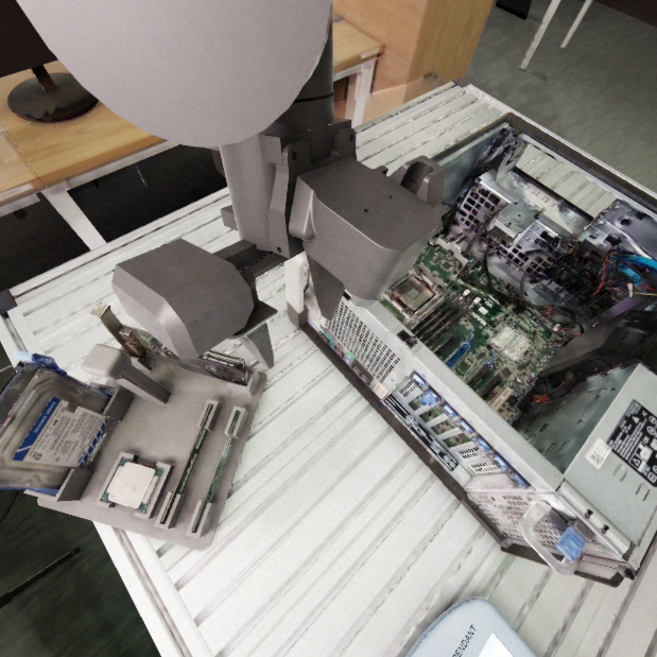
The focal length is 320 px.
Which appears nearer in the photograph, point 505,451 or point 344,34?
point 505,451

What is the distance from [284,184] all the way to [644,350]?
0.409m

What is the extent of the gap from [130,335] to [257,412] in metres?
0.186

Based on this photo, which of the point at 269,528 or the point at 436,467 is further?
the point at 436,467

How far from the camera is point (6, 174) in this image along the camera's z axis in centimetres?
69.8

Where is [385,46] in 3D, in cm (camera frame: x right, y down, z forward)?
(19.5, -96.4, 109.2)

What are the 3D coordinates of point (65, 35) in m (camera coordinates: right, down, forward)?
(-0.049, -0.054, 0.059)

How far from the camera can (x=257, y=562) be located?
1.214 ft

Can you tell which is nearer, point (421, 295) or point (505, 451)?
point (505, 451)

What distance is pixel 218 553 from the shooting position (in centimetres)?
37.1

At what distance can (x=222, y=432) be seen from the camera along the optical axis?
0.414 metres

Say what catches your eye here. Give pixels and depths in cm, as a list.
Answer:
- green ram stick (200, 438): 38.8 cm
- hard drive (31, 410): 28.5 cm
- silver cpu (131, 477): 36.9 cm

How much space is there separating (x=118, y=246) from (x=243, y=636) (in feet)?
1.923

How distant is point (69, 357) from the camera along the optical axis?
0.450 metres

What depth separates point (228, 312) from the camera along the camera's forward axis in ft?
0.461

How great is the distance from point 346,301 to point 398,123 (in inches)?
25.81

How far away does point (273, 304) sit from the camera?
518 mm

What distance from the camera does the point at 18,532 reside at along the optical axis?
1.012 metres
